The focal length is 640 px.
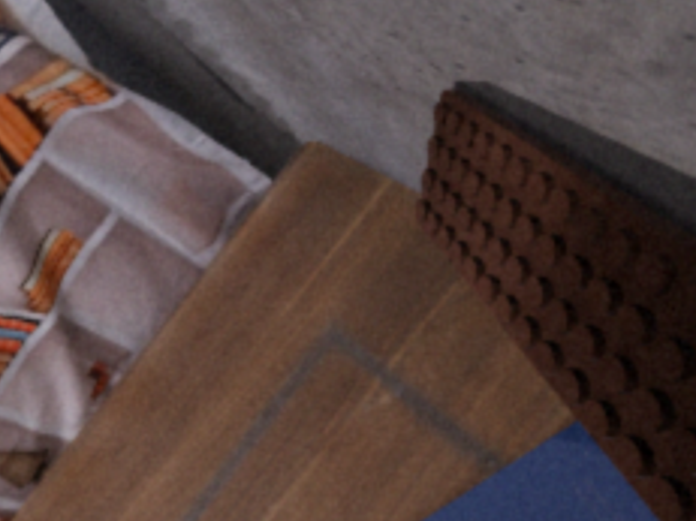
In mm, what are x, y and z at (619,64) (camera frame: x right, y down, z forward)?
(139, -115, 413)

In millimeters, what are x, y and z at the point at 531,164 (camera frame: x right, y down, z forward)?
(17, -11, 74)

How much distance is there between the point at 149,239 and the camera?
0.99 m

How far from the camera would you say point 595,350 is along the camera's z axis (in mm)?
65

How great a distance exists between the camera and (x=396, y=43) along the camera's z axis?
556 mm

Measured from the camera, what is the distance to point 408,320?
90.9 centimetres

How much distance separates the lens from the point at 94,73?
29.40 inches

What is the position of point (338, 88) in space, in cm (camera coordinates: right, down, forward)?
(-2.1, -20.5, 76.6)

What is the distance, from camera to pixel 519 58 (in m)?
0.47

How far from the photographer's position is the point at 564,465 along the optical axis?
0.77m

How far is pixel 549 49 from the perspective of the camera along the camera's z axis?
43.6 cm

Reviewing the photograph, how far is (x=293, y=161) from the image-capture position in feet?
3.57

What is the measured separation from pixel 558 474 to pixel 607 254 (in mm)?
749
